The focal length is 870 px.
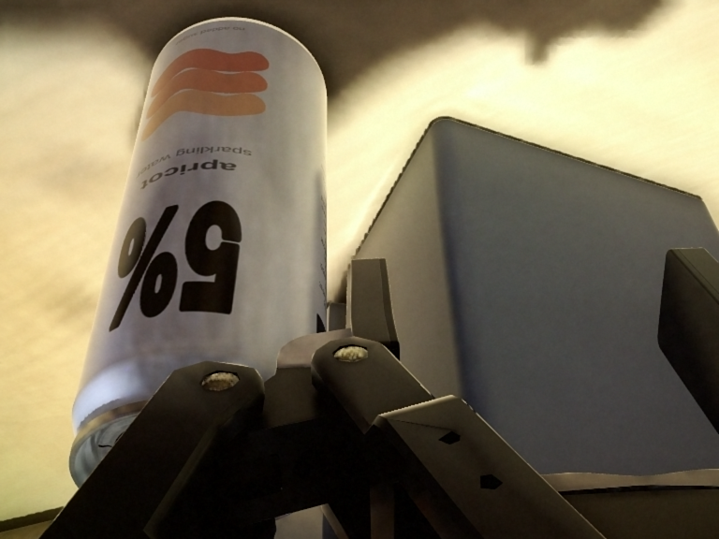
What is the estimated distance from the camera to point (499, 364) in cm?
22.3

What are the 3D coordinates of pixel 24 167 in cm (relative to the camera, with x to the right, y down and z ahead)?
(-12.0, -3.7, 31.1)

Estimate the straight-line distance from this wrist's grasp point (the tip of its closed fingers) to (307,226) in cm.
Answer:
6.6

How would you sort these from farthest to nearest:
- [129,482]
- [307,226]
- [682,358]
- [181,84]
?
[181,84] → [307,226] → [682,358] → [129,482]

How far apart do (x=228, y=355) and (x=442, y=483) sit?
9.4 cm

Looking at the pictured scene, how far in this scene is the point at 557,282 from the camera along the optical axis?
0.257 metres

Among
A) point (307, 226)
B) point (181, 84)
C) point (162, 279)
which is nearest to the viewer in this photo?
point (162, 279)

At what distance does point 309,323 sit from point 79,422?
54mm

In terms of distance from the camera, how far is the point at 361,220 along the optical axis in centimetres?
33.5

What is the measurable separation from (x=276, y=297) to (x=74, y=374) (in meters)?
0.244

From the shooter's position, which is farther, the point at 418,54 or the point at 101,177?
the point at 101,177

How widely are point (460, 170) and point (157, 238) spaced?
0.113 metres

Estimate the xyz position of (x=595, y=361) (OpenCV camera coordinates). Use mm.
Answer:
(65, 25, 239)

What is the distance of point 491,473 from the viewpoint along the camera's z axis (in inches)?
3.59

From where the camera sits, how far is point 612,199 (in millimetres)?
302

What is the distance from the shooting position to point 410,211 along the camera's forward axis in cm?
29.4

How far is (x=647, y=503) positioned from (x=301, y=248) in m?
0.127

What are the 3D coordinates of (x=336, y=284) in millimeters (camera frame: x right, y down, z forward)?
(-10, 6, 363)

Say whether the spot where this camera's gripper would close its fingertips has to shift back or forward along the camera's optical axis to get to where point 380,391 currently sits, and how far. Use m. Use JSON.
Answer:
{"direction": "back", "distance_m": 0.059}

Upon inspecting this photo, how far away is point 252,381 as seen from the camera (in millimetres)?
119

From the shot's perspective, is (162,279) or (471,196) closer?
(162,279)

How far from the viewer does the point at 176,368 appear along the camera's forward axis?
17.4 centimetres

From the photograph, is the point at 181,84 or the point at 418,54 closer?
the point at 181,84

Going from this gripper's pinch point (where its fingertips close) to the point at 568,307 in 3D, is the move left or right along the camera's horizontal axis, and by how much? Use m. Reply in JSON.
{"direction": "right", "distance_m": 0.028}

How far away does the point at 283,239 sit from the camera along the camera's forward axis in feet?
0.680

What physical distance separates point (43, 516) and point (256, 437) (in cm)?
44.3

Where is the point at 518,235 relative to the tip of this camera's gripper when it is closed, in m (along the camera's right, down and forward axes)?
(0.016, -0.015, 0.092)
